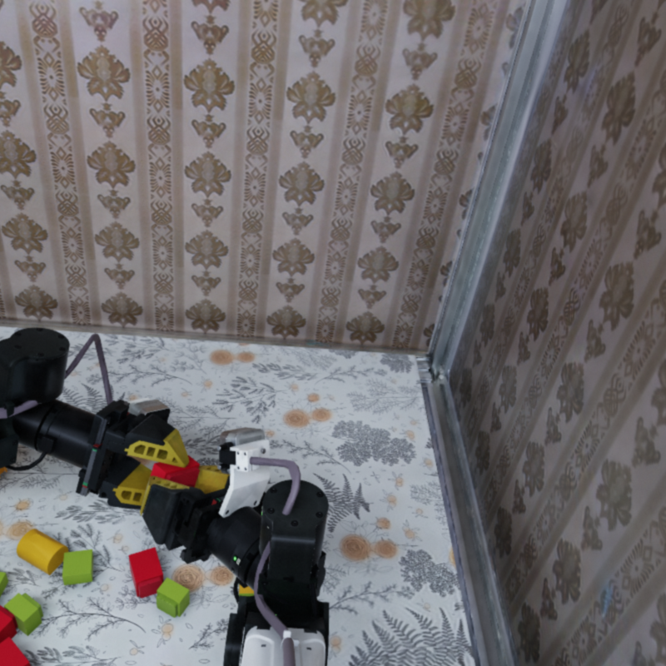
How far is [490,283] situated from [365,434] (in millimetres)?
305

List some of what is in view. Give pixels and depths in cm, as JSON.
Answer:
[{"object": "yellow-orange toy block", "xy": [51, 559], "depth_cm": 82.4}]

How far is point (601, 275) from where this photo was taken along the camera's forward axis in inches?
28.29

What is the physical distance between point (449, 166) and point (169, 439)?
59.4 cm

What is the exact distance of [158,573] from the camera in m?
0.821

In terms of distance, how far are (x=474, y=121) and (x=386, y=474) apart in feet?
1.736

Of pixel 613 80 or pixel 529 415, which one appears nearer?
pixel 613 80

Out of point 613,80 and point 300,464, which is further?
point 300,464

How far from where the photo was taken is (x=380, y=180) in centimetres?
105.4

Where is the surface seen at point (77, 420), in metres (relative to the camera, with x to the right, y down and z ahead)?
(-0.268, 0.092, 0.731)

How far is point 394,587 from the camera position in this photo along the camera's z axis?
878 millimetres

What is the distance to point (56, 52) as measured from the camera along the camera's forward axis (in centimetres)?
92.2

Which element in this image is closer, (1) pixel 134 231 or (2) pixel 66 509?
(2) pixel 66 509

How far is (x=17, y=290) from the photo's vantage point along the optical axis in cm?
116.2

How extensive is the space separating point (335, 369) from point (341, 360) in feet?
0.084

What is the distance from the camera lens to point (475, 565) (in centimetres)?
97.1

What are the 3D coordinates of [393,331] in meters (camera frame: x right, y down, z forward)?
(0.109, -0.002, 1.245)

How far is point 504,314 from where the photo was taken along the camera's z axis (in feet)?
3.282
